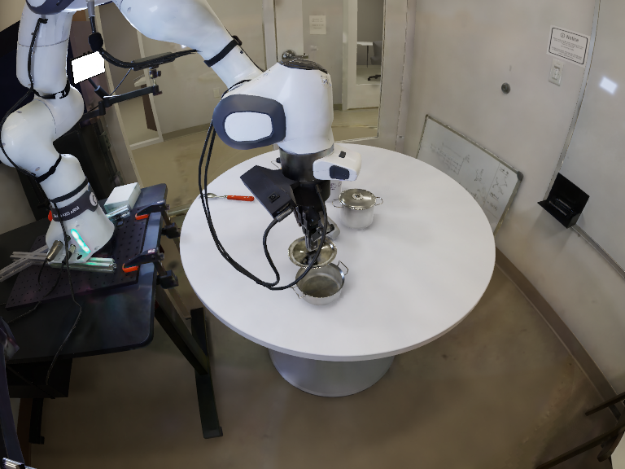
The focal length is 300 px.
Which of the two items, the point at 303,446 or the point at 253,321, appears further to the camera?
the point at 303,446

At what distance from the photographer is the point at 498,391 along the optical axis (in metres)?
1.039

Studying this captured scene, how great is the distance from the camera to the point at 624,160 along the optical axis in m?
0.708

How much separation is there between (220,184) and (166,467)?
113.2cm

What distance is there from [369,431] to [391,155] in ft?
3.557

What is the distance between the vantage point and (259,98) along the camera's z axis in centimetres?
37.2

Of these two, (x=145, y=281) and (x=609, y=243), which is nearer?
(x=145, y=281)

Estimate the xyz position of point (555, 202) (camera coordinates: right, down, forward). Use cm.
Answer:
(117.8, -15.6, 111.4)

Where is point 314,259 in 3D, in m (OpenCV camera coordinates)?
(0.003, 0.036, 0.433)

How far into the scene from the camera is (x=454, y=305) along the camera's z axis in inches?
22.67

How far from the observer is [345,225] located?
2.551 ft

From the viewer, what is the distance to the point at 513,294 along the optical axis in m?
1.445

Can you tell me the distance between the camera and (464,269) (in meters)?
0.651

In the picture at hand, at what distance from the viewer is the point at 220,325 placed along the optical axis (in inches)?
54.50

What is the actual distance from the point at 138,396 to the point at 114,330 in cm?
87.8

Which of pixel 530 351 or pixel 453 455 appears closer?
pixel 453 455

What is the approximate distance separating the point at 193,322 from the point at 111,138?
128.3 cm

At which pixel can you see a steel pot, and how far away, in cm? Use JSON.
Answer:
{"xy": [321, 291], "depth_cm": 62.1}
